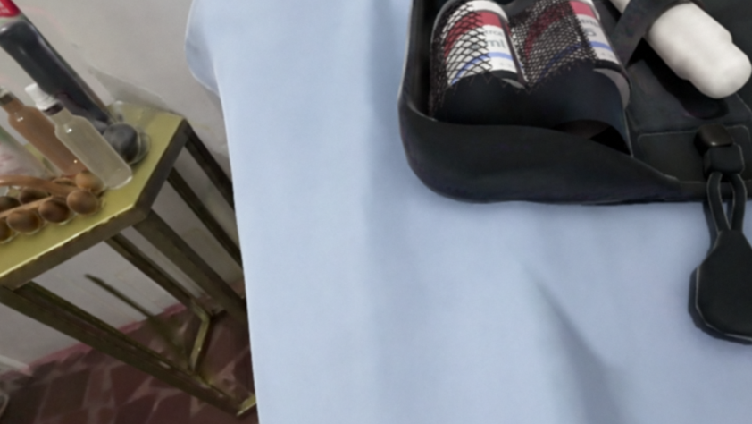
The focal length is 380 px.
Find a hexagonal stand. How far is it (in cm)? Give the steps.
Position in the image: (162, 130)
Endpoints: (81, 342), (188, 121)
Apparent span = √((188 - 81)² + (342 - 121)²) = 246 px
Real span ≈ 35.4 cm
Distance = focal length · real span / apparent span = 380 · 35.4 / 246 = 54.7 cm
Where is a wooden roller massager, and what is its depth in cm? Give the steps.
Position in the image: (12, 216)
Endpoints: (13, 174), (31, 231)
Apparent span = √((31 - 13)² + (231 - 174)²) = 60 px
Real span ≈ 6.9 cm
Distance = focal length · real span / apparent span = 380 · 6.9 / 60 = 43.7 cm
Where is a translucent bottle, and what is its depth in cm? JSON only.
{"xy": [86, 140], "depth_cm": 46.2}
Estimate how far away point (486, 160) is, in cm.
10.7
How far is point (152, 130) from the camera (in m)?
0.58
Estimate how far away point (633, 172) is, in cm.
10.4
